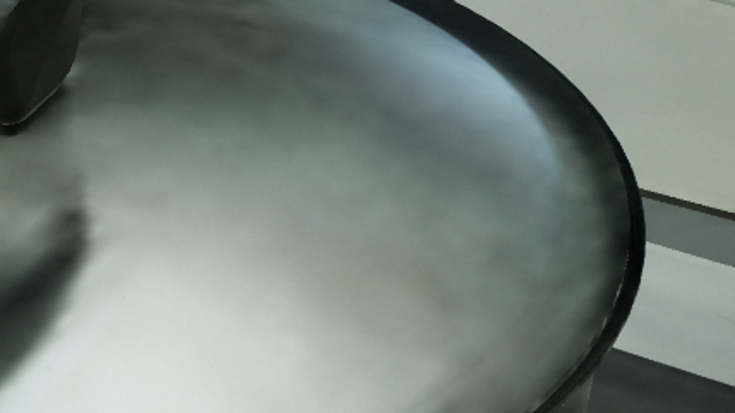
> depth of pixel x=518, y=5
(Unit: cm)
63.0 centimetres
> Less than 71 centimetres from the camera: is that where pixel x=509, y=388 is?
yep
> How far is pixel x=518, y=5 to pixel x=328, y=352 (cm)?
28.7 centimetres
> From this vantage point, how far off is pixel x=250, y=297 (cm)?
35.4 centimetres
> Give the depth of pixel x=168, y=131 relative to the camera. (Unit: cm)
37.7 centimetres
> is pixel x=21, y=177 further away than 60 centimetres from cam
nope
> Say how far pixel x=168, y=131 is from pixel x=21, y=177. (Unit: cm)
2.1 centimetres
> Where along the depth axis is pixel x=328, y=352, counting from the camera (cm)?
35.1 centimetres
